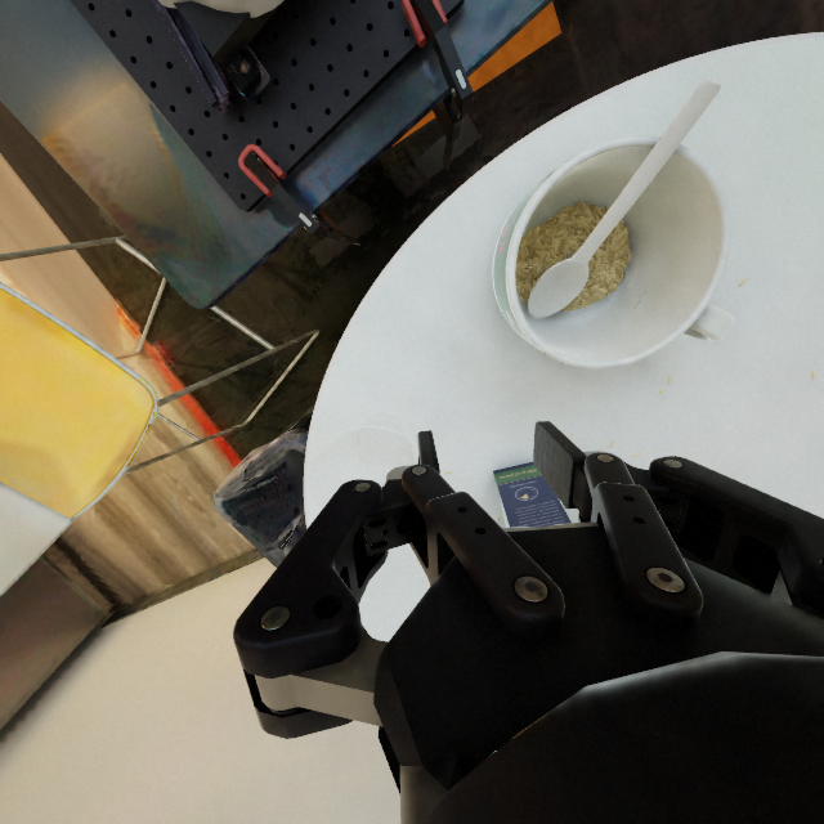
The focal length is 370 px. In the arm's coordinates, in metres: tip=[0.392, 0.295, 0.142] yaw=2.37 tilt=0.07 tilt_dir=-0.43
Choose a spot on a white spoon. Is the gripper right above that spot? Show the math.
White spoon: pixel (569, 286)
Where the gripper would land: (456, 363)
Error right in the image ≈ 0.079 m
Error up in the image ≈ 0.059 m
Image right, in the arm's axes = (cos(yaw), sin(yaw)) = (cos(2.37), sin(2.37)) = (-0.717, 0.697)
Image up, in the arm's axes = (-sin(yaw), cos(yaw)) = (-0.697, -0.717)
Move = error right × image right + error up × image up = 0.079 × (-0.717, 0.697) + 0.059 × (-0.697, -0.717) = (-0.098, 0.013) m
Target = tip + move = (0.392, 0.295) + (-0.098, 0.013) = (0.294, 0.308) m
Length of the move = √((-0.098)² + 0.013²) = 0.099 m
Lined up (within 0.02 m)? 0.099 ≥ 0.02, so no
